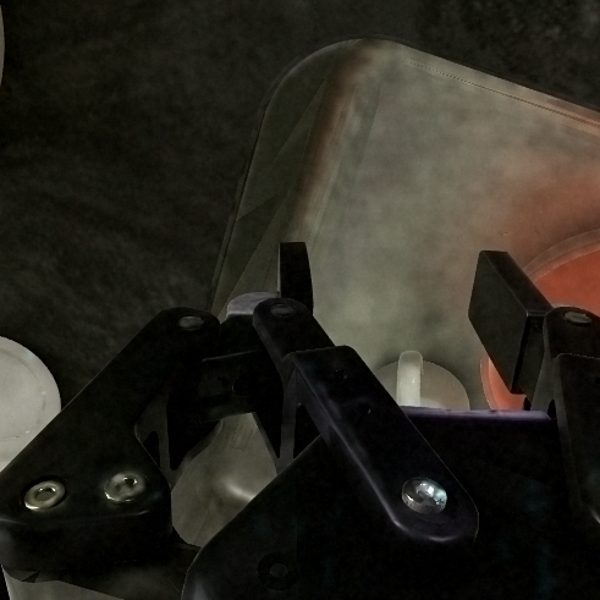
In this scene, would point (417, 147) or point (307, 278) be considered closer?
point (307, 278)

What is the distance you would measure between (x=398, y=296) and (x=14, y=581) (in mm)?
355

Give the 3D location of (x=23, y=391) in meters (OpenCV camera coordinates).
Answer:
(-0.135, 0.045, 0.291)

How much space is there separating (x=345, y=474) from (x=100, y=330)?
232 millimetres

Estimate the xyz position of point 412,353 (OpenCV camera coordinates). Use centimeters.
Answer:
(6.8, 3.3, 37.5)

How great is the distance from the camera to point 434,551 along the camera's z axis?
0.071 m

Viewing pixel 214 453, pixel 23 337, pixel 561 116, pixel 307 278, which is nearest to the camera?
pixel 307 278

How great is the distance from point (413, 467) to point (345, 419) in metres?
0.012

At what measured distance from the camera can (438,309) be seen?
0.413m

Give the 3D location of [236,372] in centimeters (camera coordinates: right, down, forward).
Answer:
(-1.3, 1.4, 12.2)

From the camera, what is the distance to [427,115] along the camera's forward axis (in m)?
0.353

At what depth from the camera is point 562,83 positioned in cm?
20.3

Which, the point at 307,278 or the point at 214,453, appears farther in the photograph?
the point at 214,453

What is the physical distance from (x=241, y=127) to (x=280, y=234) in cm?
15.7

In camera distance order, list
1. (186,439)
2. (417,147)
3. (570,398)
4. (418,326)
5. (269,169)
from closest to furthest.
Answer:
1. (570,398)
2. (186,439)
3. (269,169)
4. (417,147)
5. (418,326)

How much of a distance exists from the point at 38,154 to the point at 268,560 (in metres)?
0.233

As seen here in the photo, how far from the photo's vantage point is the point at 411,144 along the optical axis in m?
0.363

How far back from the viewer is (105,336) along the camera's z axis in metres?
0.294

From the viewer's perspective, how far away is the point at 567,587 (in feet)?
0.241

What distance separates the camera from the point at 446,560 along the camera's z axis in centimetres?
7.2

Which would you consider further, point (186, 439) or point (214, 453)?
point (214, 453)

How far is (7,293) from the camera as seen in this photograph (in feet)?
0.968

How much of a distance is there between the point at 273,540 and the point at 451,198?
327 millimetres
